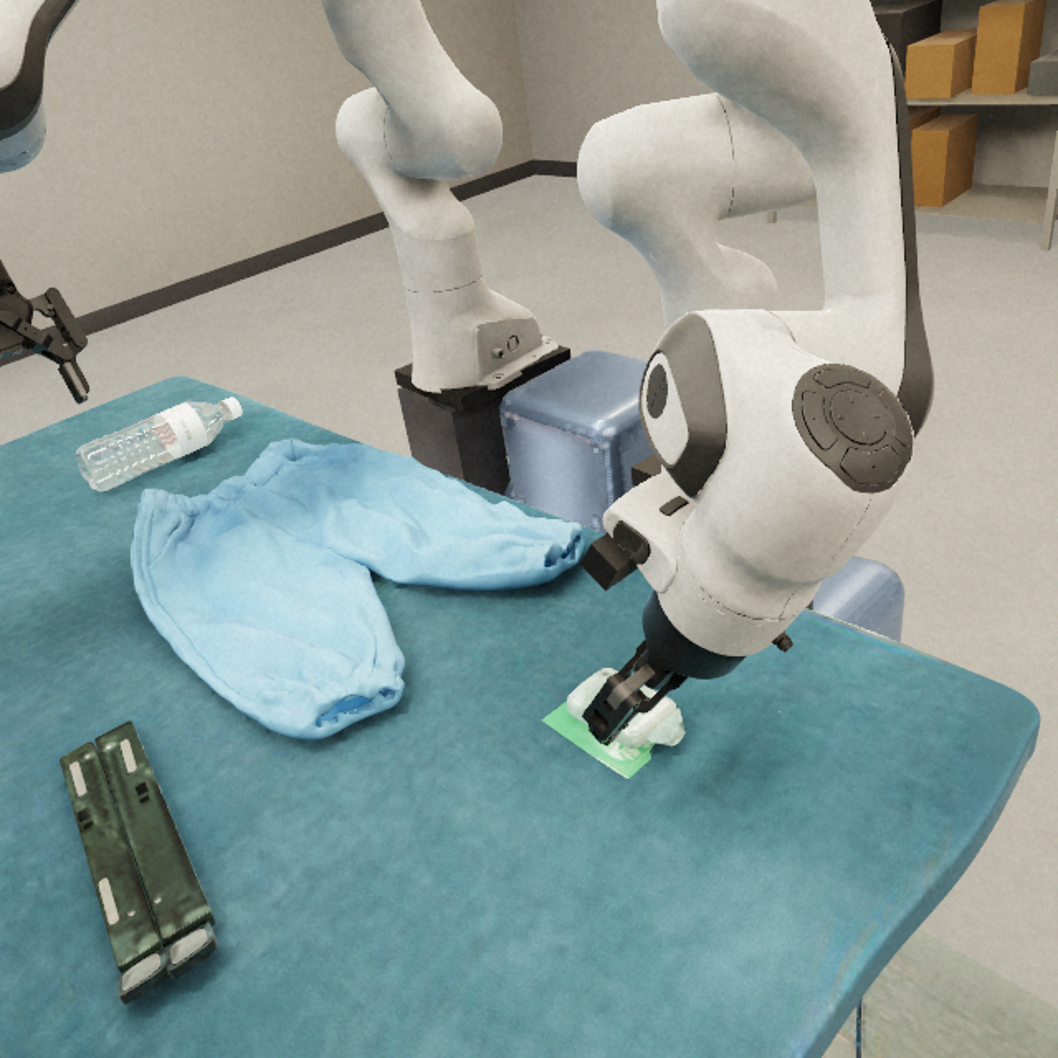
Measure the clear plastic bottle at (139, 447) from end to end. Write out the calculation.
Physical span ≈ 21.0 cm
Edges: (81, 474), (228, 407)
Apparent span = √((228 - 81)² + (474 - 407)²) = 162 px
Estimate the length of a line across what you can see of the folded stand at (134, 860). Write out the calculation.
Physical span ≈ 6.8 cm
Edges: (90, 871), (184, 848)
Apparent span = √((184 - 90)² + (871 - 848)²) = 97 px
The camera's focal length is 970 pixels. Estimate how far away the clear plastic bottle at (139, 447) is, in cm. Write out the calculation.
Distance from the camera = focal length · physical span / apparent span = 970 · 21.0 / 162 = 125.7 cm
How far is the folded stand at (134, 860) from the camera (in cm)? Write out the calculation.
Distance from the camera = focal length · physical span / apparent span = 970 · 6.8 / 97 = 68.0 cm
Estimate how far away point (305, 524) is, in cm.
108.8
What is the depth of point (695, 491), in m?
0.558
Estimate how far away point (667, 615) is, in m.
0.601
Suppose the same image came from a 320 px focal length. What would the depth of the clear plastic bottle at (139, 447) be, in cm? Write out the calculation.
Distance from the camera = focal length · physical span / apparent span = 320 · 21.0 / 162 = 41.5 cm
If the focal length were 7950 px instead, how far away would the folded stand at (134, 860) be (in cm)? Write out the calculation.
Distance from the camera = focal length · physical span / apparent span = 7950 · 6.8 / 97 = 557.3 cm
